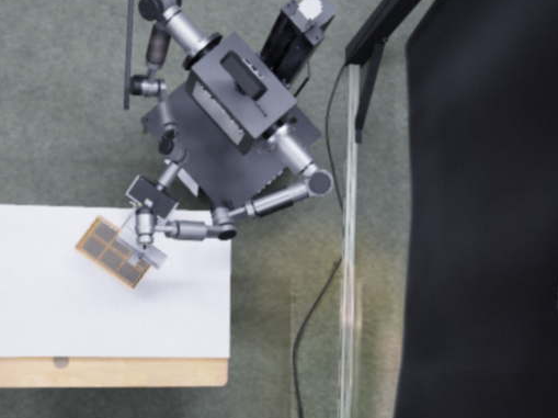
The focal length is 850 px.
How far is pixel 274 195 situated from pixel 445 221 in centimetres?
73.3

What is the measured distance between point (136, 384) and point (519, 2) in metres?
1.674

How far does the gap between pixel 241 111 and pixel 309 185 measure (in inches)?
11.96

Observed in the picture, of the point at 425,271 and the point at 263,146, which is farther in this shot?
the point at 425,271

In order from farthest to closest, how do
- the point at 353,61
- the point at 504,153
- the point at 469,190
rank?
1. the point at 353,61
2. the point at 469,190
3. the point at 504,153

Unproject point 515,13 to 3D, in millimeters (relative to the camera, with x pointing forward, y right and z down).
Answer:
(2480, 671, -553)

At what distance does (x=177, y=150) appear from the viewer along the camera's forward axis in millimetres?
2728

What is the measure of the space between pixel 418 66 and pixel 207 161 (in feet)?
3.103

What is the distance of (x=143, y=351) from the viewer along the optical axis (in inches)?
110.67

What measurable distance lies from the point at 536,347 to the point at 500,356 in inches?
9.05

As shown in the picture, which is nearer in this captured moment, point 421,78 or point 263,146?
point 263,146

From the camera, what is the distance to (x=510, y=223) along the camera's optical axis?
240.7 centimetres

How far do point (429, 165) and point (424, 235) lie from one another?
26.5 centimetres

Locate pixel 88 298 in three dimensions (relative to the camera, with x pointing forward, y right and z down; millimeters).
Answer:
(2805, -633, 298)

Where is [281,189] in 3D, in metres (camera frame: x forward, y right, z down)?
(2.594, 0.006, -0.059)

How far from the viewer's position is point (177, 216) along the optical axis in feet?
9.538

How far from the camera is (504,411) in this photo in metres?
2.344

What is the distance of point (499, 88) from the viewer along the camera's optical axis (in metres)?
2.550

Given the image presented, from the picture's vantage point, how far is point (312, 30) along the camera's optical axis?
2427mm

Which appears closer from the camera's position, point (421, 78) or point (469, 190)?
point (469, 190)

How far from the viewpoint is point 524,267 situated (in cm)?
228.0

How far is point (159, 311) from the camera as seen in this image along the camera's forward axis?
2843 millimetres

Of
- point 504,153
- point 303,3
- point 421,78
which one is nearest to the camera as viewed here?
point 303,3
